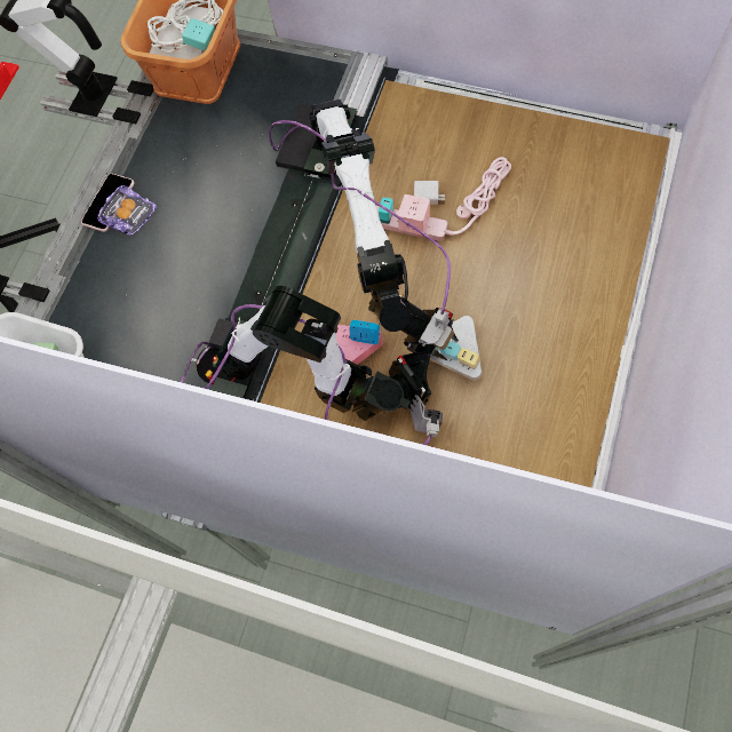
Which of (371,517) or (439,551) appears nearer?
(371,517)

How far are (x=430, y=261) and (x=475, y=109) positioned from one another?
44.0 cm

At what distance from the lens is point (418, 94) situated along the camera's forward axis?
198.0 centimetres

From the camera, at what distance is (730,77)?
1424 mm

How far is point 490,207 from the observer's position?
6.030 feet

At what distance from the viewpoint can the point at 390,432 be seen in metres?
1.65

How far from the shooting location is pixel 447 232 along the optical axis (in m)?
1.80

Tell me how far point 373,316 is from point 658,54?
33.36 inches

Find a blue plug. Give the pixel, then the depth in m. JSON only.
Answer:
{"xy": [364, 333], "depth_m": 1.661}

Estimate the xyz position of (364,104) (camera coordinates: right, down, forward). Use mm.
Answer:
(-4, -651, 1978)

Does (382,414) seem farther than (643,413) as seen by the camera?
Yes

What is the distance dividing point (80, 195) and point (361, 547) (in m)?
1.19

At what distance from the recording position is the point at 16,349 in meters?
0.76

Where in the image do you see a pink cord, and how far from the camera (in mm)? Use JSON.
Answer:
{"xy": [461, 209], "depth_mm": 1802}

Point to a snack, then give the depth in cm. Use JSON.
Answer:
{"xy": [122, 209], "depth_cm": 186.8}

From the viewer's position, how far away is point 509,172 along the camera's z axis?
187.1 cm

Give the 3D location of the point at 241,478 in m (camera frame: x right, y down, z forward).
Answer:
(-0.161, 0.146, 1.032)

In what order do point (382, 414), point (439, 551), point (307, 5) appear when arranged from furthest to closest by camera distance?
point (307, 5)
point (382, 414)
point (439, 551)

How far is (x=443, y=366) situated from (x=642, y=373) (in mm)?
403

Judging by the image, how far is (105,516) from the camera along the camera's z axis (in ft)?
5.84
